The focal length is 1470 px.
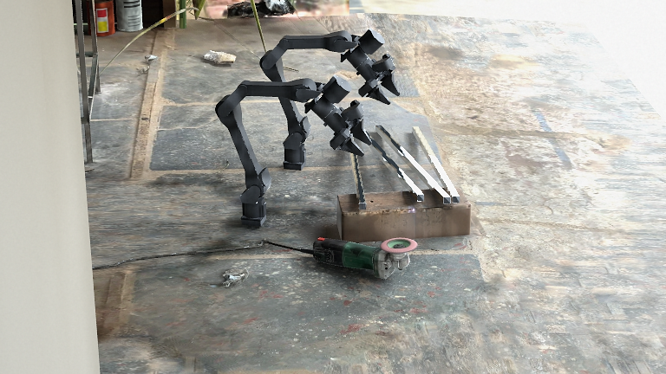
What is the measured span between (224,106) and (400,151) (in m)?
0.766

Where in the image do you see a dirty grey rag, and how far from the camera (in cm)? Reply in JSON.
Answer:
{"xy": [233, 279], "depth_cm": 415.0}

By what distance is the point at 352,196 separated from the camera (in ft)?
14.602

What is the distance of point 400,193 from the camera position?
176.13 inches

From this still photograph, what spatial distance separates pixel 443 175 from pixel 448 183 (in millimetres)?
92

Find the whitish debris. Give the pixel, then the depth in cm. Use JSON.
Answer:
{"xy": [210, 54], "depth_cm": 600.1}

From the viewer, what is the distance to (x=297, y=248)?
430.9 centimetres

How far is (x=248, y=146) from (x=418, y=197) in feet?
1.749

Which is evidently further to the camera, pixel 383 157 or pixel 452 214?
pixel 383 157

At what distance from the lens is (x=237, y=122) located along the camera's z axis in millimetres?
4380

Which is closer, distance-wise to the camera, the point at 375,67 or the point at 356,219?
the point at 356,219

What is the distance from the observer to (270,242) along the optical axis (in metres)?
4.352

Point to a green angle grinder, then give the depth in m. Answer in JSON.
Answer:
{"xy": [336, 254], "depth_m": 4.205}

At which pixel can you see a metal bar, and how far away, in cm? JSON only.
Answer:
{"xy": [362, 197], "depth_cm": 435.7}

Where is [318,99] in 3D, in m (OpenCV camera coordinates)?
(-0.042, -0.254, 4.287)

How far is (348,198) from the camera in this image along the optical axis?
443.9 cm

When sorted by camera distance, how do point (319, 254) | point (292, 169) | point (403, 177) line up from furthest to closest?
1. point (292, 169)
2. point (403, 177)
3. point (319, 254)

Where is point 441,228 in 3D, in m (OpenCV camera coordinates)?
(0.326, 0.123, 4.406)

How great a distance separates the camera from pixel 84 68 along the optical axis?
4840 mm

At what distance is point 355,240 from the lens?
438.1cm

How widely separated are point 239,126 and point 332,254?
0.500m
